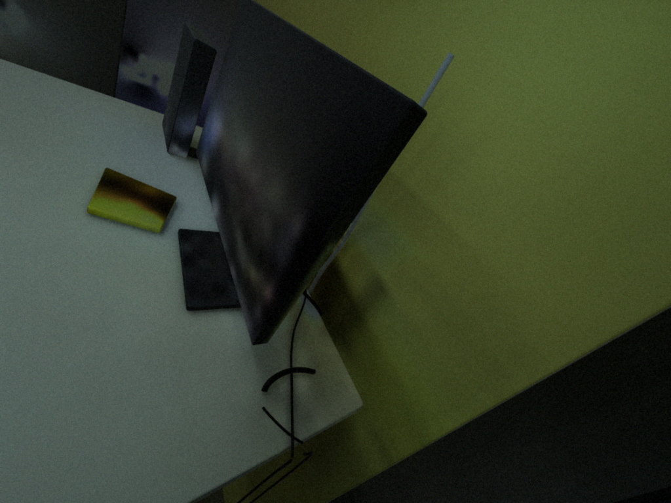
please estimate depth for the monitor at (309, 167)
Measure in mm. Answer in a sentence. The camera's distance to the monitor at (309, 167) comes out to 294mm.
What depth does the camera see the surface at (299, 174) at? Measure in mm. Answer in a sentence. Seen from the camera, the surface at (299, 174) lies at a depth of 307mm.
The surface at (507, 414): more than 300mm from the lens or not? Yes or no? Yes
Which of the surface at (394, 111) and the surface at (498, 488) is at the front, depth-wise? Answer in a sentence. Of the two, the surface at (394, 111) and the surface at (498, 488), the one nearest the camera is the surface at (394, 111).
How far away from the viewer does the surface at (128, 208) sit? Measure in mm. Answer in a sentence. The camera is separated from the surface at (128, 208) by 462mm.
